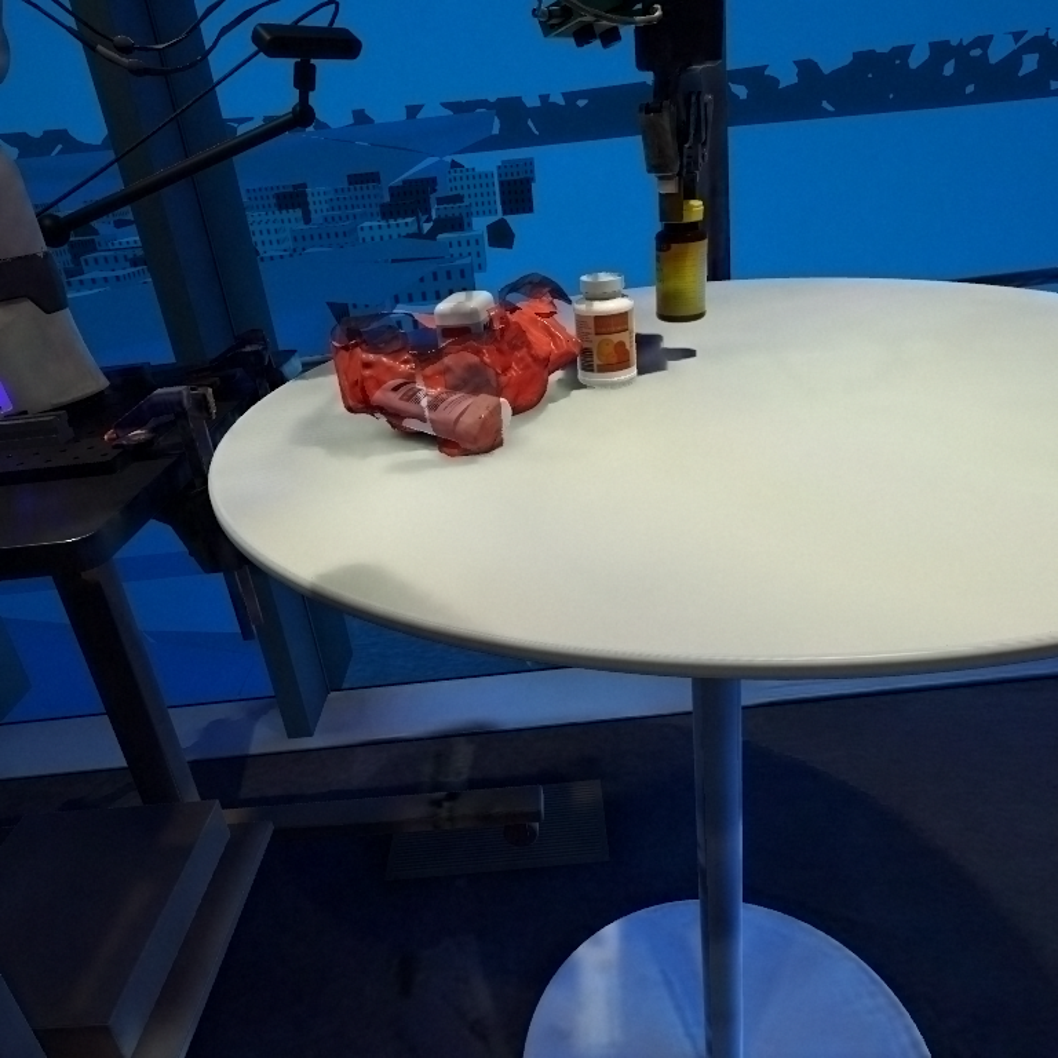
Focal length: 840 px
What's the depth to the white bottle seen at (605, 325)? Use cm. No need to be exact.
75
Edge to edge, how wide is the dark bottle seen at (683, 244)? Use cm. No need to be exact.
5
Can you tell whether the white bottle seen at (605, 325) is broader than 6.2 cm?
No
